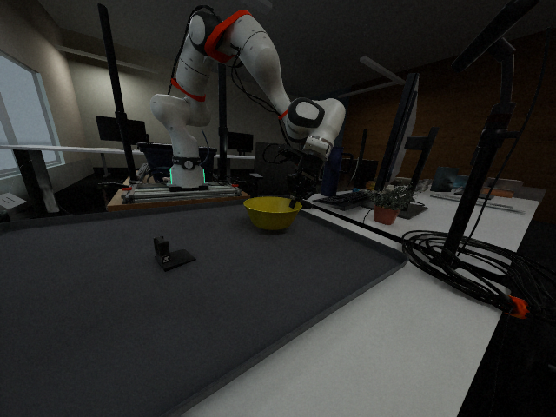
What is the depth value of the black monitor at pixel column 393, row 162, in cm? Return JSON.
=> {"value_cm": 60.2}
Now find how far the yellow bowl at pixel column 265, row 214 is from the small black stand at pixel column 171, row 262. Use cm. Return JSON.
=> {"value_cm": 23.4}
Determine whether the potted plant at pixel column 390, row 213 or the dark blue tumbler at pixel column 331, row 186 is closer to the camera. Return JSON.
=> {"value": "potted plant"}
How much distance separates the camera from the coiled black cable at pixel column 521, row 310, in cm? Return JSON.
=> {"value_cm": 29.3}
How far away does the small black stand at pixel column 171, row 262 sit from the point where this was shot, in cm? Return JSON.
=> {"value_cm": 36.6}
